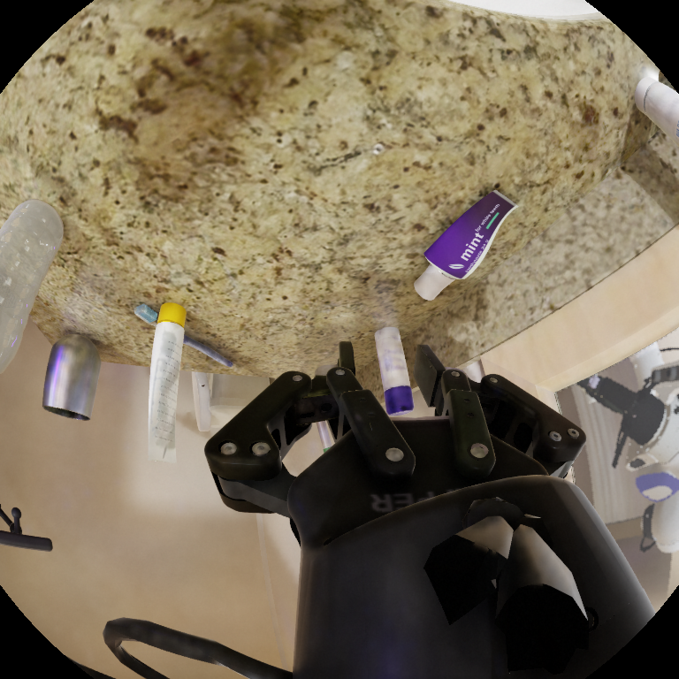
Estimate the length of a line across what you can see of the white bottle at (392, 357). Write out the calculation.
True span ≈ 3.4 cm
Edges: (378, 360), (404, 355)
Apparent span = √((404 - 378)² + (360 - 355)²) = 26 px
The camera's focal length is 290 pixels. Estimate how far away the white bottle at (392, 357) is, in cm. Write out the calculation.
Distance from the camera = focal length × true span / apparent span = 290 × 3.4 / 26 = 37.9 cm
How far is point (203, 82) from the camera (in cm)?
9.8
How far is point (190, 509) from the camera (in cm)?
116.9
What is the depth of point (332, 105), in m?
0.126
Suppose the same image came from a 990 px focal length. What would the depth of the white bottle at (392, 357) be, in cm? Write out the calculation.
Distance from the camera = focal length × true span / apparent span = 990 × 3.4 / 26 = 129.5 cm
